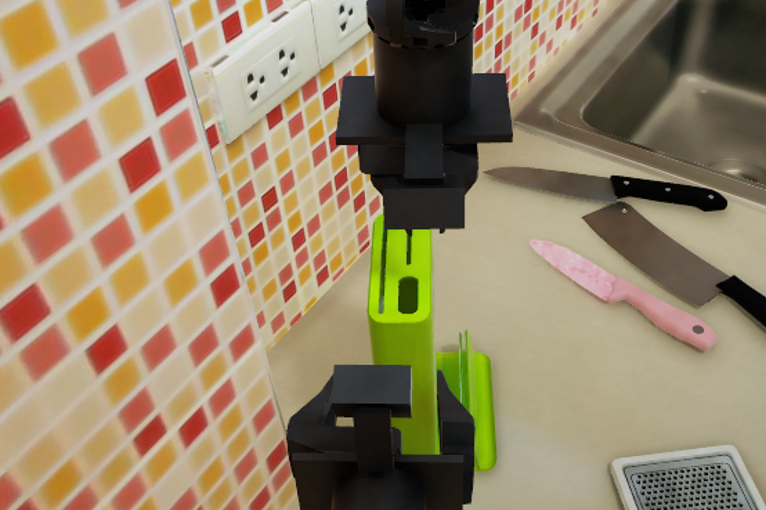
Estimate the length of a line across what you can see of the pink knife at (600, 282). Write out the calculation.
Actual size ≈ 22.4 cm
Edges: (529, 244), (714, 343)
Size in the image = sqrt((714 - 529)^2 + (343 - 244)^2) = 210 px
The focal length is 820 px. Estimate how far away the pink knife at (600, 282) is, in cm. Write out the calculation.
Depth = focal length * actual size / size in the image = 820 * 22.4 / 210 = 87.5 cm
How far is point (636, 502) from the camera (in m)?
0.695
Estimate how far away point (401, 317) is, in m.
0.606
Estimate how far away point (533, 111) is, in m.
1.102
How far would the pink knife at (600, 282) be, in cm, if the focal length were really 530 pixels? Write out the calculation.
Depth = focal length * actual size / size in the image = 530 * 22.4 / 210 = 56.5 cm
